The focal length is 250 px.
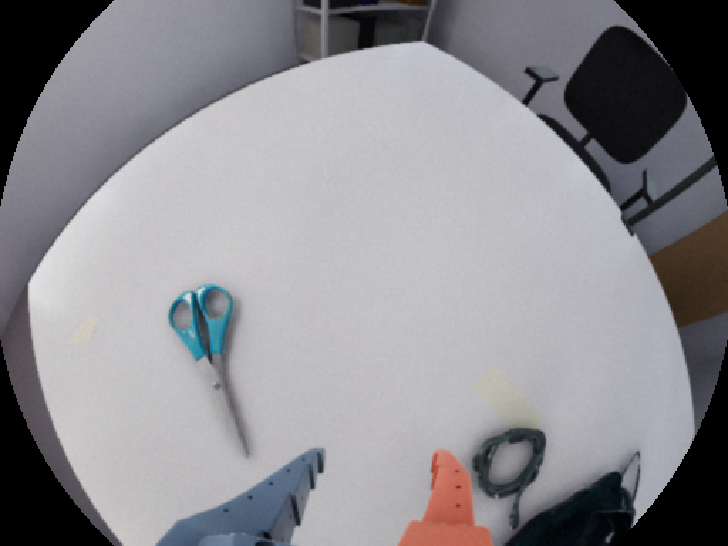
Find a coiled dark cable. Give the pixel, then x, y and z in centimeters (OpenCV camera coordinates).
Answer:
(528, 477), at (13.7, 17.1, 13.2)

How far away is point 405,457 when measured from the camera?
14.9cm

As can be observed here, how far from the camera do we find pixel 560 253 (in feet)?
0.712

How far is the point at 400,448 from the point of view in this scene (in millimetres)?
151

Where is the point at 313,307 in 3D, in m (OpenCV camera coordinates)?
(-0.036, 0.025, 0.179)

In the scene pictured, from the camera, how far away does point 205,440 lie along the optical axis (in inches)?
5.41

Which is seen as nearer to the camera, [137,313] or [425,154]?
[137,313]

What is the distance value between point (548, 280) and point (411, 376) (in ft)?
0.540

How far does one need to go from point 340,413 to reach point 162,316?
163 mm

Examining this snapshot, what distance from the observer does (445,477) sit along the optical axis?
64 millimetres

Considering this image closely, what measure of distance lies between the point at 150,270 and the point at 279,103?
9.33 inches

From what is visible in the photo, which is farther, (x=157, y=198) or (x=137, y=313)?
(x=157, y=198)

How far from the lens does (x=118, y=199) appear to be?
0.193 m

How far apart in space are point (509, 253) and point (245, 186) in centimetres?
25.1

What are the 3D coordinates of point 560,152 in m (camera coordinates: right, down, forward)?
(0.306, -0.186, 0.281)

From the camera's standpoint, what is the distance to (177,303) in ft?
0.533

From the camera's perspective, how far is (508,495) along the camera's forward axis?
13.1cm

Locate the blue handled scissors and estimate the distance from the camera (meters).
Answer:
[215, 376], 0.150 meters
